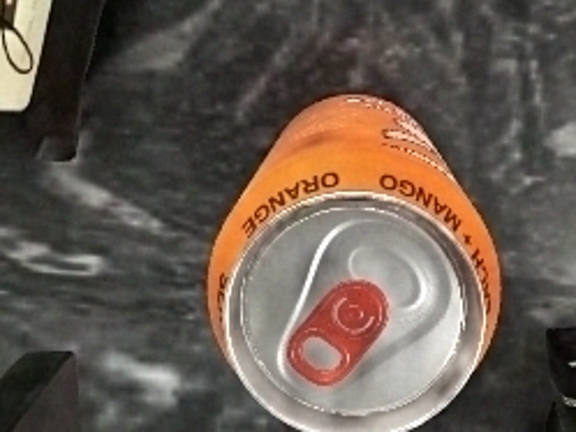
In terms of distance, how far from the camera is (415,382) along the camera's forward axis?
0.557ft

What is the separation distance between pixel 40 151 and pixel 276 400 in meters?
0.149

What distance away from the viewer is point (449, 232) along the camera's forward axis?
0.515 ft

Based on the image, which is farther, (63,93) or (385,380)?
(63,93)

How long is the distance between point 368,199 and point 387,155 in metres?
0.012

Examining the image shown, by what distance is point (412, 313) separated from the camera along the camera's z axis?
16.6cm

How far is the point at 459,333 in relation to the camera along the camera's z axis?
16.7cm

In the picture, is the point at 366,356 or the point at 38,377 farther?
the point at 366,356

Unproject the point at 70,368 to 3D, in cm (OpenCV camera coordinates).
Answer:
(-3.2, 2.2, 12.0)

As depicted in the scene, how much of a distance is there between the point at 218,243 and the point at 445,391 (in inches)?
2.29

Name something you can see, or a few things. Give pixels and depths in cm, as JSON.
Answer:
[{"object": "orange drink can", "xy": [308, 315], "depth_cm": 16.8}]

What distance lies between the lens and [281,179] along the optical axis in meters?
0.170

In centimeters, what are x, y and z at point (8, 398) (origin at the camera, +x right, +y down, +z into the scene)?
(-3.6, 2.3, 10.6)

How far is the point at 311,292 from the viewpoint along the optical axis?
0.167m

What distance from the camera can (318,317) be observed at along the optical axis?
167 mm

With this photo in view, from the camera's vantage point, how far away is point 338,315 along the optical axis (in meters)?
0.167

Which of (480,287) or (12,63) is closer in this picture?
(480,287)
